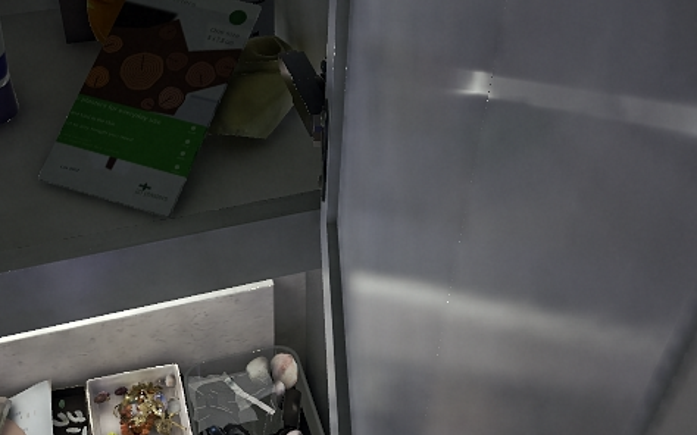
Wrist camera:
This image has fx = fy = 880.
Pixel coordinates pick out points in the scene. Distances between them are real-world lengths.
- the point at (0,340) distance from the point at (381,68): 0.801 m
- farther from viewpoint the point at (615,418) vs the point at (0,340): the point at (0,340)
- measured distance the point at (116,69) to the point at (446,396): 0.510 m
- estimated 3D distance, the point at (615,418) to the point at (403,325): 0.165 m
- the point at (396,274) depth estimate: 0.248 m
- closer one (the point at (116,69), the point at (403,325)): the point at (403,325)
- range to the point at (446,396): 0.139 m
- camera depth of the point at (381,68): 0.283 m
